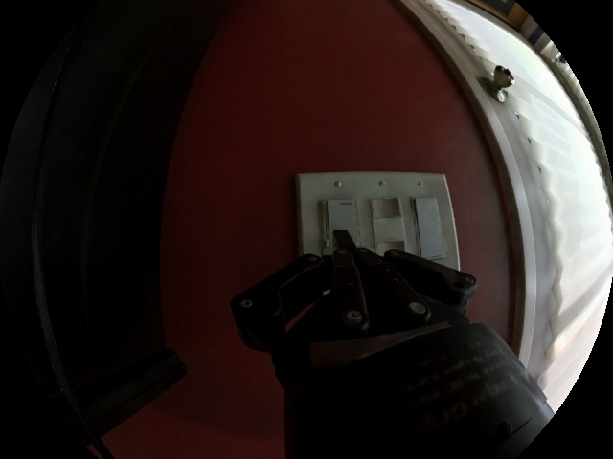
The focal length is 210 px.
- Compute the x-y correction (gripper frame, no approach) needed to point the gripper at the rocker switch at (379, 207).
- 45 mm right, 20 mm up.
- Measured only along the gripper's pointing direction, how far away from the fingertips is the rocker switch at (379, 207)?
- Approximately 33 mm.
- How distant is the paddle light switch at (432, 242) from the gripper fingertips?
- Approximately 101 mm.
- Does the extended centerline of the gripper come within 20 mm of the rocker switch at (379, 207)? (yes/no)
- No.
